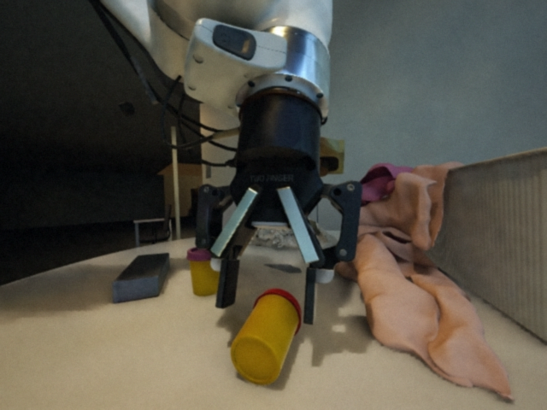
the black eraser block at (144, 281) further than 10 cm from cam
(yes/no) Yes
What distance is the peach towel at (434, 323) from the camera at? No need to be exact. 19 cm
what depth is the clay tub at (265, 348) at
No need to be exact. 14 cm
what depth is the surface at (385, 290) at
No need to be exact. 22 cm
